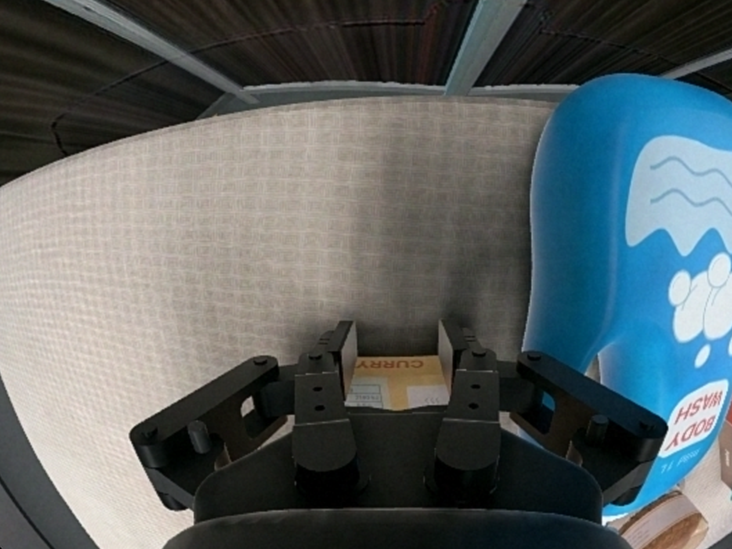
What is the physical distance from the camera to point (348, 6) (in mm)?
358

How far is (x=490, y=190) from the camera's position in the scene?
14.0cm

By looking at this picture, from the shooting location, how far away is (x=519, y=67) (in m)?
0.533

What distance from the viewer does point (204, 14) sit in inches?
13.70

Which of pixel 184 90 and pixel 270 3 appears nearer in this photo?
pixel 270 3

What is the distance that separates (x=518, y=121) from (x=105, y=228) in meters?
0.236

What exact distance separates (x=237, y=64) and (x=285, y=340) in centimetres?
64.5

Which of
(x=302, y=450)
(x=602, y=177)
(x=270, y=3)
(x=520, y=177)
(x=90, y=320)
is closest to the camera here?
(x=302, y=450)

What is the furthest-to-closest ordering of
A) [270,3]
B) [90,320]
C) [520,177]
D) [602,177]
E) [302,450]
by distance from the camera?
[270,3]
[90,320]
[520,177]
[602,177]
[302,450]

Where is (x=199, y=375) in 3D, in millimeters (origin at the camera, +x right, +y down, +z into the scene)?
(-98, 60, 177)

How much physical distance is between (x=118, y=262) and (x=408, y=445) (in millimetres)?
193

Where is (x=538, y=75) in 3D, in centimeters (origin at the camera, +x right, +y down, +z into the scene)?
(37.4, -43.5, 57.7)

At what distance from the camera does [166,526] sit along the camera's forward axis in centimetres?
23.3

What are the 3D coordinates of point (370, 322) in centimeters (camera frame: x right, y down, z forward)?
(0.2, 2.3, 15.9)

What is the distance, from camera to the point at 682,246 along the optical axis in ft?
0.260

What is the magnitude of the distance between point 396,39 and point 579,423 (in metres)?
0.574

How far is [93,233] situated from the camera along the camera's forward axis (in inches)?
6.51

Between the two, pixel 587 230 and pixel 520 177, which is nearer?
pixel 587 230

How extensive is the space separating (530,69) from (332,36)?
410mm

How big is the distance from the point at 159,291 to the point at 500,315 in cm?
18.3

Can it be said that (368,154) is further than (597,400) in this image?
Yes

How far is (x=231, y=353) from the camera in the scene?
0.171 m

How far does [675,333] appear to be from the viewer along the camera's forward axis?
86 millimetres
